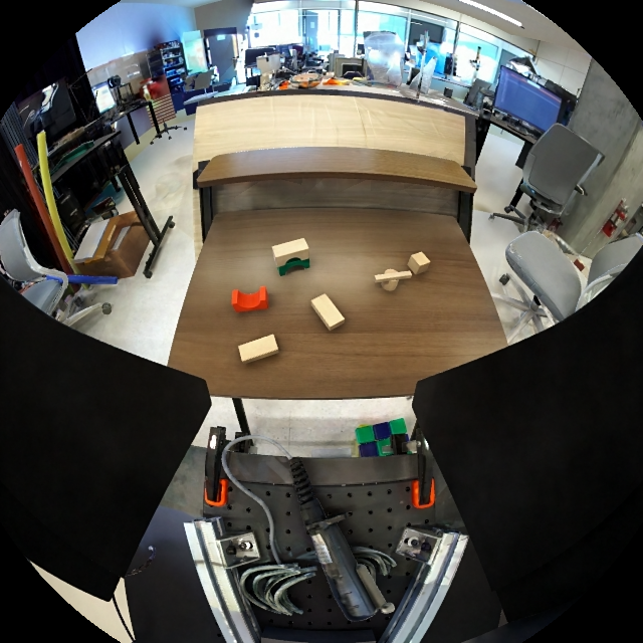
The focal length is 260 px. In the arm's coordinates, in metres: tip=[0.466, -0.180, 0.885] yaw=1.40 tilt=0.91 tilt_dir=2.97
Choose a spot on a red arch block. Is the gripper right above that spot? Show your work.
Red arch block: at (241, 300)
Spot straight below the gripper: (319, 451)
Gap right in the image ≈ -0.135 m
Gap up in the image ≈ 0.228 m
Image right, in the arm's axes = (cos(yaw), sin(yaw)) = (cos(1.40), sin(1.40)) = (0.170, 0.985)
Image up, in the arm's axes = (-sin(yaw), cos(yaw)) = (-0.985, 0.170)
Move = gap right * image right + gap up * image up = -0.135 * (0.170, 0.985) + 0.228 * (-0.985, 0.170) = (-0.248, -0.094) m
Target = tip + move = (0.466, -0.180) + (-0.248, -0.094) = (0.218, -0.274) m
Distance to move = sqrt((-0.248)^2 + (-0.094)^2) = 0.265 m
Lined up (within 0.02 m)? 0.265 >= 0.02, so no
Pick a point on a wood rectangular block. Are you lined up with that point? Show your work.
Wood rectangular block: at (265, 350)
Spot straight below the gripper: (319, 451)
Gap right in the image ≈ -0.081 m
Gap up in the image ≈ 0.137 m
Image right, in the arm's axes = (cos(yaw), sin(yaw)) = (cos(1.40), sin(1.40)) = (0.170, 0.985)
Image up, in the arm's axes = (-sin(yaw), cos(yaw)) = (-0.985, 0.170)
Move = gap right * image right + gap up * image up = -0.081 * (0.170, 0.985) + 0.137 * (-0.985, 0.170) = (-0.149, -0.056) m
Target = tip + move = (0.466, -0.180) + (-0.149, -0.056) = (0.317, -0.236) m
Distance to move = sqrt((-0.149)^2 + (-0.056)^2) = 0.159 m
Lined up (within 0.02 m)? 0.159 >= 0.02, so no
